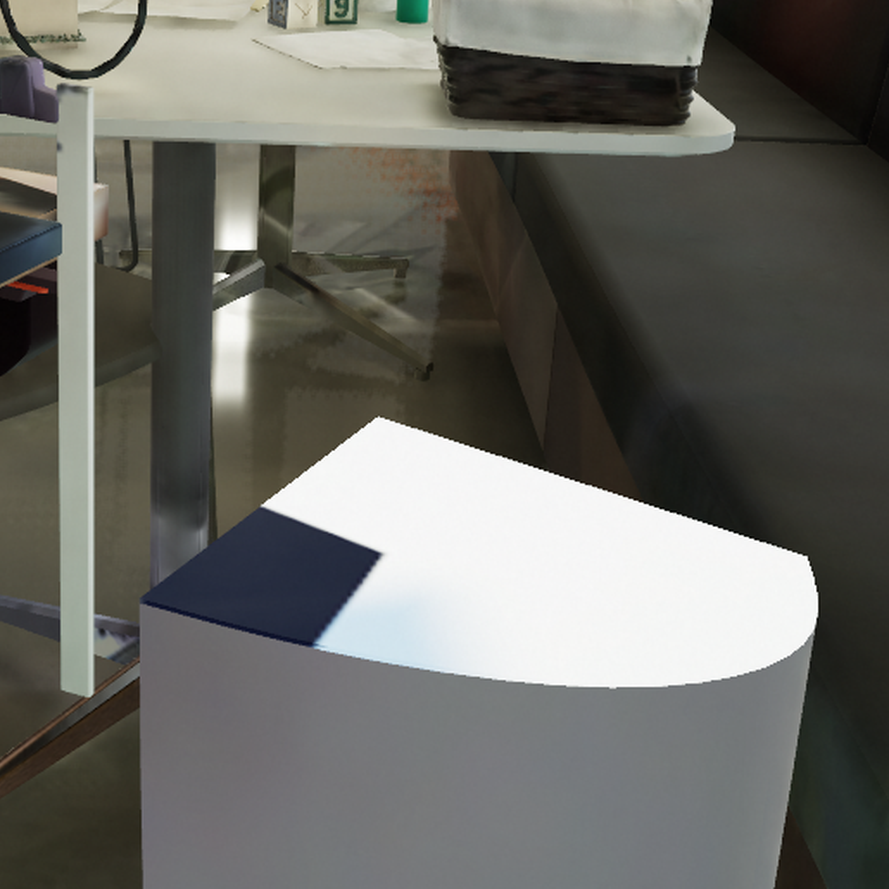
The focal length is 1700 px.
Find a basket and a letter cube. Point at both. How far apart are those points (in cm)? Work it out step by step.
Basket: pixel (582, 18), depth ≈ 111.4 cm
Letter cube: pixel (297, 2), depth ≈ 141.7 cm
Gap in the image plane ≈ 21.0 cm
Depth gap = 141.7 − 111.4 = 30.3 cm
Straight-line distance = √(gap in the image plane² + depth gap²) = √(21.0² + 30.3²) = 36.9 cm
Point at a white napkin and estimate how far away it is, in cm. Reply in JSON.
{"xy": [340, 56], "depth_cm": 131.5}
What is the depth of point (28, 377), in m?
1.45
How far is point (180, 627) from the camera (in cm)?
63.9
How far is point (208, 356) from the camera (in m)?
1.56
